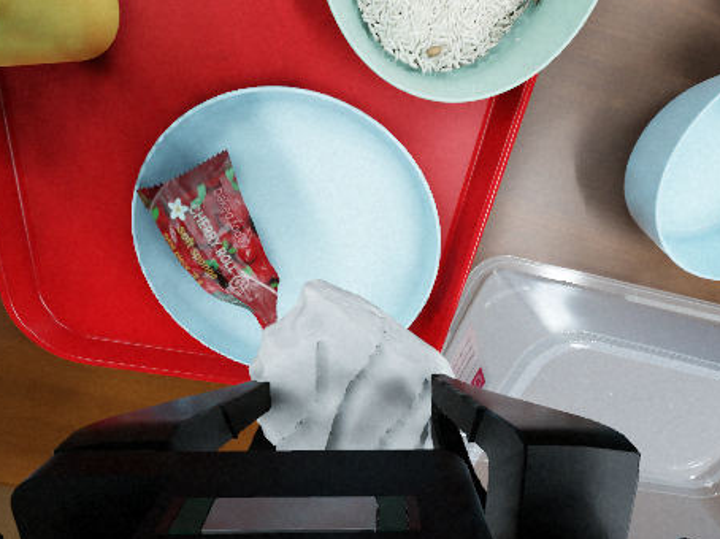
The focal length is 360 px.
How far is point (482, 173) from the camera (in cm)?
22.0
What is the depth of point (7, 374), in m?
0.292
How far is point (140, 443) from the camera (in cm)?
6.2
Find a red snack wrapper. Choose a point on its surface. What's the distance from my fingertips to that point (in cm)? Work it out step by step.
Where the fingertips would meet: pixel (359, 391), depth: about 14.0 cm
Red snack wrapper: pixel (200, 225), depth: about 22.3 cm
Ahead = object depth - fingertip depth = 22.3 - 14.0 = 8.3 cm
Right of the fingertips: about -10.0 cm
Down from the fingertips: about -7.2 cm
Straight-line distance = sqrt(ahead^2 + right^2 + down^2) = sqrt(8.3^2 + (-10.0)^2 + (-7.2)^2) = 14.9 cm
